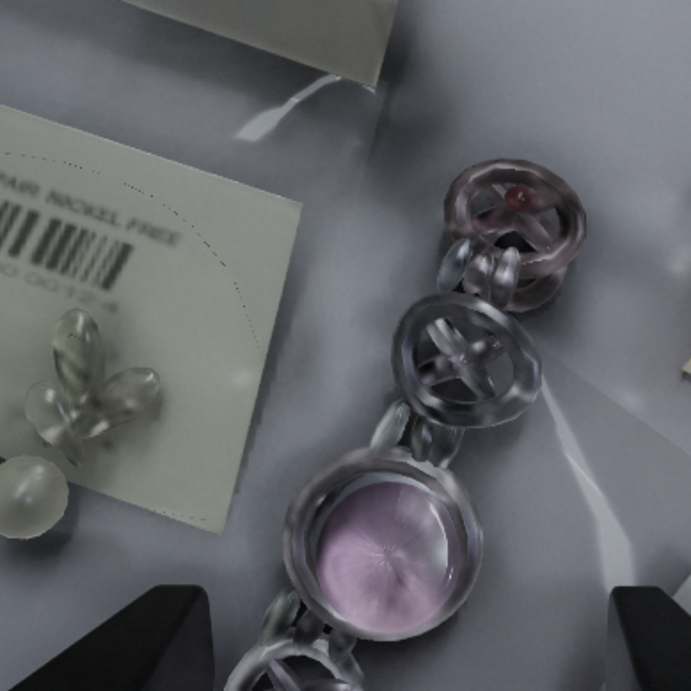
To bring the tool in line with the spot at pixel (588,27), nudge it right.
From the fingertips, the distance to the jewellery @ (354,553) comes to 1.3 cm.
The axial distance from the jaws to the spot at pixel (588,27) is 4.0 cm.
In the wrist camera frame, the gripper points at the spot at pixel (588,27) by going up.
